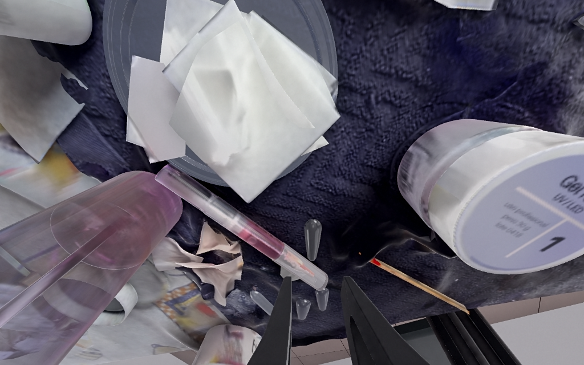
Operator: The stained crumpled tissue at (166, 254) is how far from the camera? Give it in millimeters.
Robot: 123mm
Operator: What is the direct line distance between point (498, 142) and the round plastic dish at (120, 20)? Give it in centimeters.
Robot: 14.6cm
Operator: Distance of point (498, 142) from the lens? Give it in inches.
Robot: 2.4in
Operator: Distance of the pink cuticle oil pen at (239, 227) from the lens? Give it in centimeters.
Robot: 11.0cm
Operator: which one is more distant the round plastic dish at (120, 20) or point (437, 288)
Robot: point (437, 288)
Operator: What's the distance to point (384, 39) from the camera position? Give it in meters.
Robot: 0.079m
